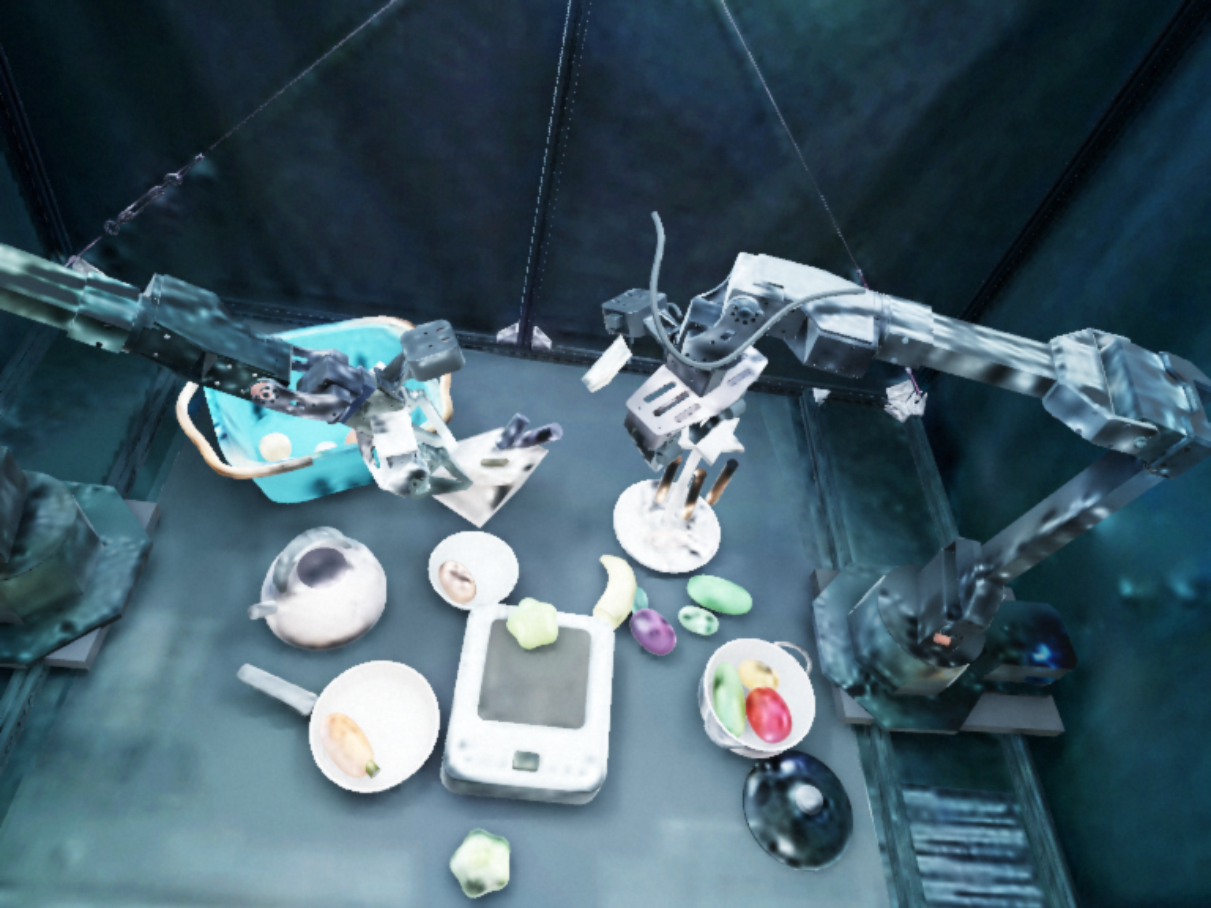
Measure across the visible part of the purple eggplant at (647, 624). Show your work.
Physical size ≈ 6.8 cm
Endpoints: (632, 605), (669, 652)
Size in pixels = √((669 - 632)² + (652 - 605)²) = 60 px
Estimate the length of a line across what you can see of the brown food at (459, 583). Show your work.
Physical size ≈ 5.5 cm
Endpoints: (440, 564), (474, 598)
Size in pixels = √((474 - 440)² + (598 - 564)²) = 48 px
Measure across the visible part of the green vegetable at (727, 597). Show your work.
Physical size ≈ 7.7 cm
Endpoints: (689, 582), (750, 607)
Size in pixels = √((750 - 689)² + (607 - 582)²) = 66 px
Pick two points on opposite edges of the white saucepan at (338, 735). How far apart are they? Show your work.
Physical size ≈ 10.1 cm
Endpoints: (337, 676), (340, 784)
Size in pixels = √((340 - 337)² + (784 - 676)²) = 108 px
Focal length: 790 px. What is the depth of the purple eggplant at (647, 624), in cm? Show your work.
Depth = focal length · physical size / size in pixels = 790 · 6.8 / 60 = 89.5 cm
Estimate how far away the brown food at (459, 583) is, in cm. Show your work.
Depth = focal length · physical size / size in pixels = 790 · 5.5 / 48 = 90.5 cm
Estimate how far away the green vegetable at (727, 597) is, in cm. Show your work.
Depth = focal length · physical size / size in pixels = 790 · 7.7 / 66 = 92.2 cm
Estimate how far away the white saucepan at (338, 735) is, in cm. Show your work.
Depth = focal length · physical size / size in pixels = 790 · 10.1 / 108 = 73.9 cm
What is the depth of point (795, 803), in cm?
80.5
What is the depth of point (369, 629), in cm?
84.1
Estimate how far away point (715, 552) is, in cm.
98.3
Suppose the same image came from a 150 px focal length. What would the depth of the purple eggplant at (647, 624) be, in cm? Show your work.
Depth = focal length · physical size / size in pixels = 150 · 6.8 / 60 = 17.0 cm
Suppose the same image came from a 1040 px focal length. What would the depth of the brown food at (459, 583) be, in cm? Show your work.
Depth = focal length · physical size / size in pixels = 1040 · 5.5 / 48 = 119.2 cm
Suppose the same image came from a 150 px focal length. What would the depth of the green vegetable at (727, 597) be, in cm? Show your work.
Depth = focal length · physical size / size in pixels = 150 · 7.7 / 66 = 17.5 cm
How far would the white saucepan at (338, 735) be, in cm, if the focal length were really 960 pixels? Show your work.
Depth = focal length · physical size / size in pixels = 960 · 10.1 / 108 = 89.8 cm
